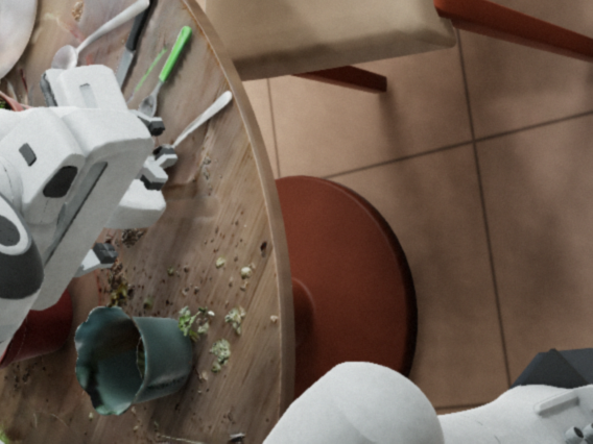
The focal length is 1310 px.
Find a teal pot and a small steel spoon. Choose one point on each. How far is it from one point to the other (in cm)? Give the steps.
Teal pot: at (128, 345), depth ≈ 154.1 cm
Small steel spoon: at (207, 116), depth ≈ 150.0 cm
Difference in the image plane ≈ 28.5 cm
Depth difference = 154.1 - 150.0 = 4.1 cm
Total distance = sqrt(difference in the image plane^2 + depth difference^2) = sqrt(28.5^2 + 4.1^2) = 28.8 cm
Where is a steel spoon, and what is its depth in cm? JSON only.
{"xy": [68, 52], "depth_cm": 168.7}
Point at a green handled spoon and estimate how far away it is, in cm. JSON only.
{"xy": [180, 48], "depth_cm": 153.7}
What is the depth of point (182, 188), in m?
1.531
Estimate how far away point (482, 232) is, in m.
2.125
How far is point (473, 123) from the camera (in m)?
2.151
